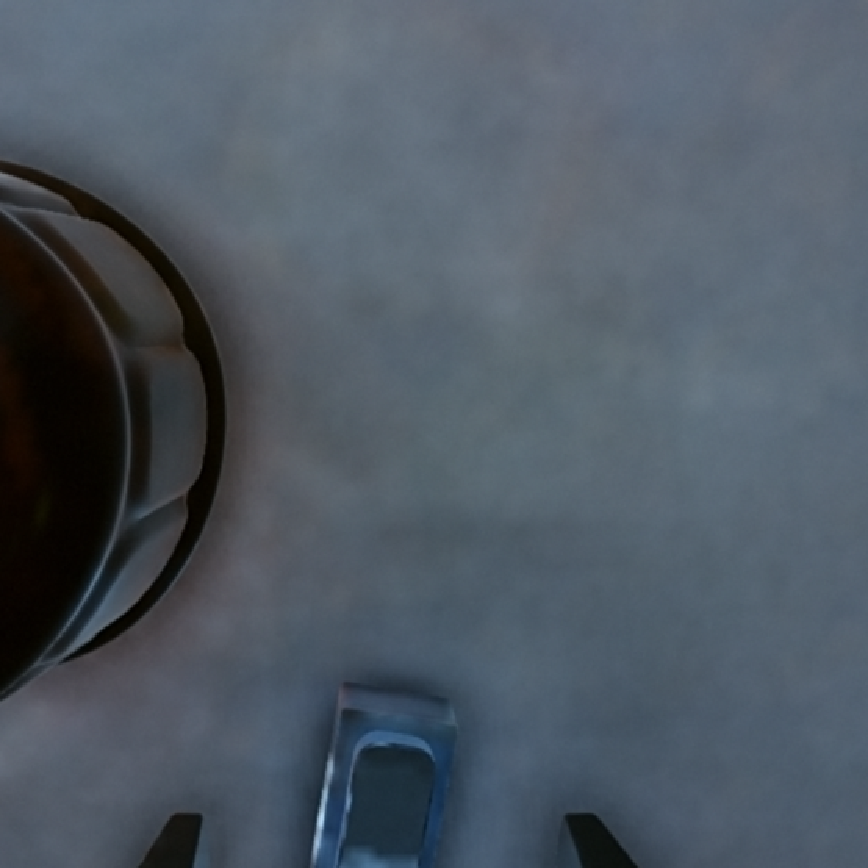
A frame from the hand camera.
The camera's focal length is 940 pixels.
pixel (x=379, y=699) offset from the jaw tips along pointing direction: 13mm
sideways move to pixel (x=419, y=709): Right by 5mm
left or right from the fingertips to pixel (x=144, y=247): Left
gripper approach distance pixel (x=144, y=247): 25mm
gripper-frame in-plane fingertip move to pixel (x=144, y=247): Left by 28mm; up by 72mm
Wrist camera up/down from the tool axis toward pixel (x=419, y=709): Up
